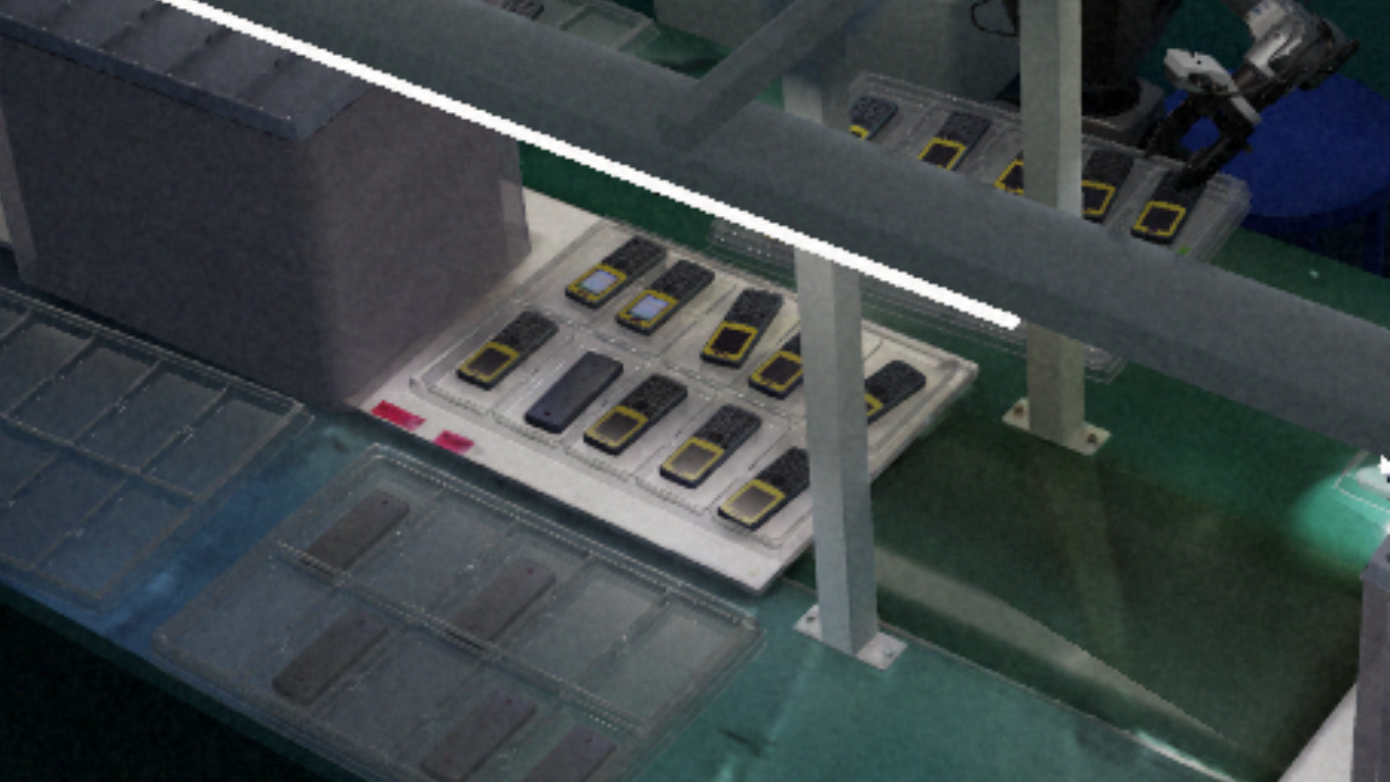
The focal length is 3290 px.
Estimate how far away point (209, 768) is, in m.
4.112
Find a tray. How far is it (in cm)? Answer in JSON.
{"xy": [487, 673], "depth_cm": 311.0}
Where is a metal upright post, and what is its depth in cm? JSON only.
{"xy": [1052, 151], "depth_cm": 310.3}
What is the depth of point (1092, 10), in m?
3.618
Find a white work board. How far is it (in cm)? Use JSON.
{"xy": [673, 542], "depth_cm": 323.7}
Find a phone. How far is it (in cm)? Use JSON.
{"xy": [624, 420], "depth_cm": 336.7}
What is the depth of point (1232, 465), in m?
3.272
